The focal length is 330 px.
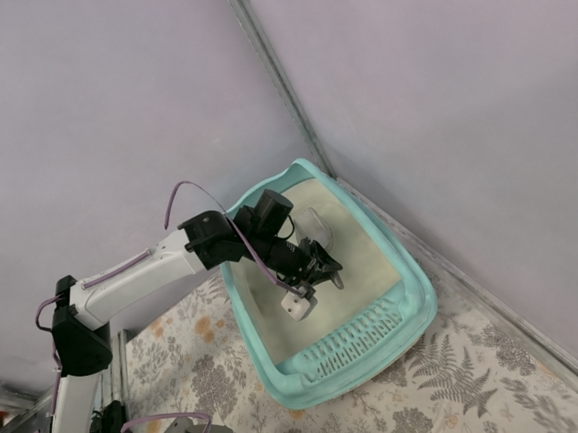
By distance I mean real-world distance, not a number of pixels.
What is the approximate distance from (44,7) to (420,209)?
709 millimetres

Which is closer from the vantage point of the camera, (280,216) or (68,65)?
(280,216)

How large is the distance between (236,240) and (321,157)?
473mm

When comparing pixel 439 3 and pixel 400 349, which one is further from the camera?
pixel 400 349

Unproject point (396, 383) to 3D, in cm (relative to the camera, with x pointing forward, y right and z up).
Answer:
(54.0, 17.8, -27.4)

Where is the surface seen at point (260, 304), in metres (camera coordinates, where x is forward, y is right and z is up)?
(0.745, -0.064, -0.201)

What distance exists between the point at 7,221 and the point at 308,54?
672mm

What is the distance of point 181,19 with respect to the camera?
611mm

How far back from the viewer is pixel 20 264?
2.345 feet

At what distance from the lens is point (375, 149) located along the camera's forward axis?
22.96 inches

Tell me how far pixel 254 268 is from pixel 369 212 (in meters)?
0.336

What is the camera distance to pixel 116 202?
0.736 meters

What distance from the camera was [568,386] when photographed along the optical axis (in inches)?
17.89

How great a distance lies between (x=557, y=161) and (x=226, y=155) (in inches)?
25.49

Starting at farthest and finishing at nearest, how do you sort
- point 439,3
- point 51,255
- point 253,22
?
point 51,255
point 253,22
point 439,3

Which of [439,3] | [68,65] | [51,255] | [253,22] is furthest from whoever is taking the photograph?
[51,255]

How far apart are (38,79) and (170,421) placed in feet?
2.296

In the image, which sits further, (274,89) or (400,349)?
(274,89)

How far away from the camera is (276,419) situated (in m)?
0.591

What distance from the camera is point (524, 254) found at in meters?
0.407

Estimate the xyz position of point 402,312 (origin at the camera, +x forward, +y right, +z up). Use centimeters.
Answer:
(49.5, 17.1, -14.5)

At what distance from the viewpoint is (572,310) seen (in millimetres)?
400

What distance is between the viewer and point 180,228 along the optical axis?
50.9 centimetres
